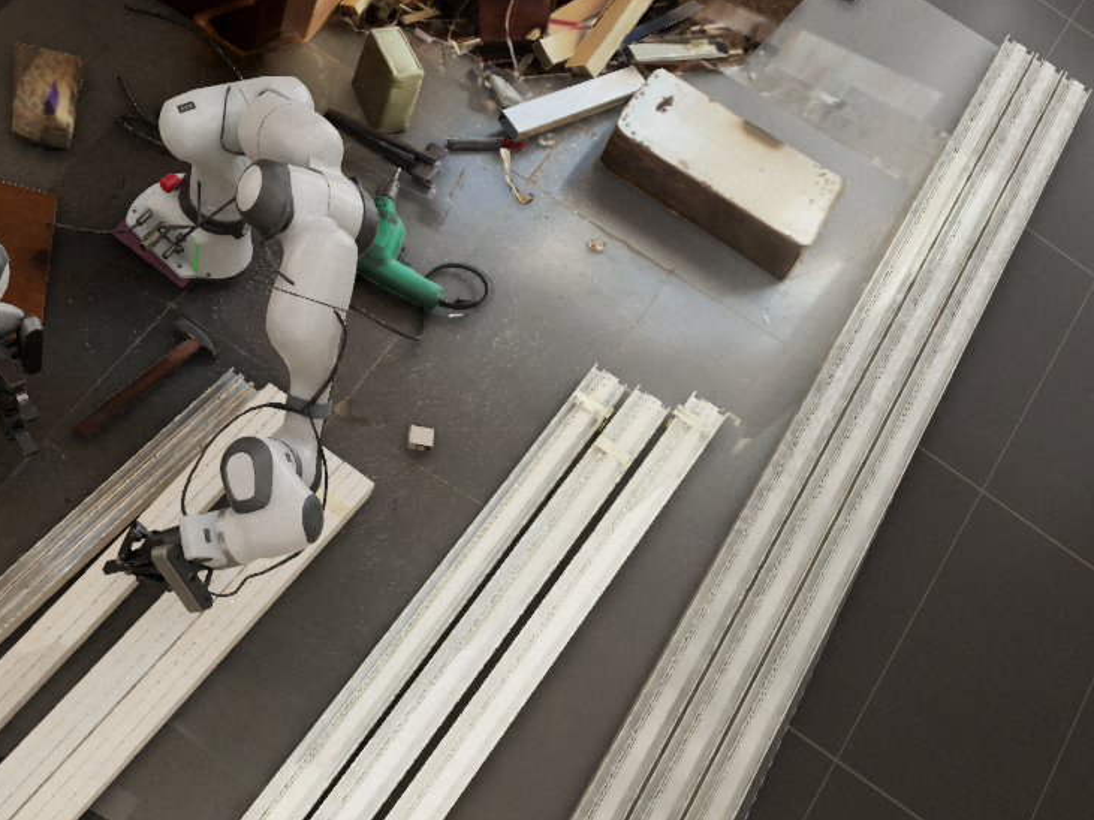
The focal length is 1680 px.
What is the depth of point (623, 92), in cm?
346.3
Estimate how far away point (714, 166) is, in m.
3.347
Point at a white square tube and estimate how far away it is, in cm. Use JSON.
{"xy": [594, 95], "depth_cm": 343.0}
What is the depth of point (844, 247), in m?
3.509
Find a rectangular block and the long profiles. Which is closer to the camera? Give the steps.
Rectangular block: pixel (766, 196), depth ≈ 335.4 cm
Long profiles: pixel (753, 699), depth ≈ 290.1 cm
Depths: 290.1 < 335.4
Closer: long profiles
